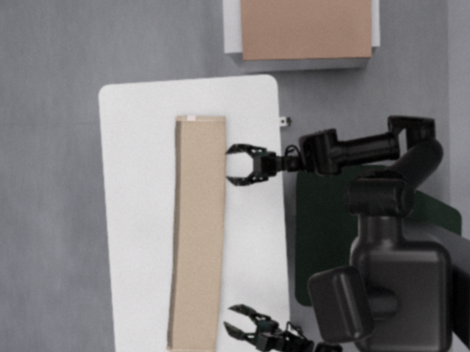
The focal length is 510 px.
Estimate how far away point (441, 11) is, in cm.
238.5
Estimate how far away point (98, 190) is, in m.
2.539
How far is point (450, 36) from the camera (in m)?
2.387
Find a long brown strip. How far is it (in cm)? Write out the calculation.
Position in the image: (193, 212)
Edge pixels: (173, 234), (223, 236)
Apparent size = √((223 − 173)² + (236 − 234)²) = 50 px
Actual size ≈ 17.2 cm
Depth = focal length × actual size ÷ apparent size = 510 × 17.2 ÷ 50 = 175.4 cm
